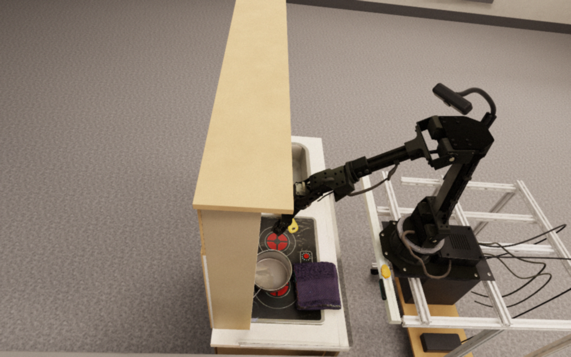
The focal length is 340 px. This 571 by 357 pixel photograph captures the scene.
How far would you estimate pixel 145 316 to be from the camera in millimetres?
1320

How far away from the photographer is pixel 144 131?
6.611 feet

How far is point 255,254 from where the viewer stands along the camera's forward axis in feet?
1.585

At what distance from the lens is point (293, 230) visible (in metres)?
0.884

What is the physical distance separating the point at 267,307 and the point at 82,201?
1.301 m

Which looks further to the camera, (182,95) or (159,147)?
(182,95)

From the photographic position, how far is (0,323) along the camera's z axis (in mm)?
1249

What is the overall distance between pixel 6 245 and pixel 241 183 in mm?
1556

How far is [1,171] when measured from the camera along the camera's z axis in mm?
1707

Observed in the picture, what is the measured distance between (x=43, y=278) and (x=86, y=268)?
156 mm

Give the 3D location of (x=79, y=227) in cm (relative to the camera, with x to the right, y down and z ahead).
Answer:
(-92.3, 22.1, 154.4)

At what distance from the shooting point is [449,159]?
0.572 metres

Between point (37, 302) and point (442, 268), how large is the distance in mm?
1429

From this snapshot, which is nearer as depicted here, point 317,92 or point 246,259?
point 246,259

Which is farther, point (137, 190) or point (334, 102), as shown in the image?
point (334, 102)

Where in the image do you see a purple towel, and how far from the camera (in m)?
(311,282), 0.779 m

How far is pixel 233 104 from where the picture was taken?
51.0 cm

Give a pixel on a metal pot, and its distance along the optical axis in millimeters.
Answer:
[275, 265], 811 millimeters

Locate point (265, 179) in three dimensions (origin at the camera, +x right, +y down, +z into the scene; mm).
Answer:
(-25, 2, 415)
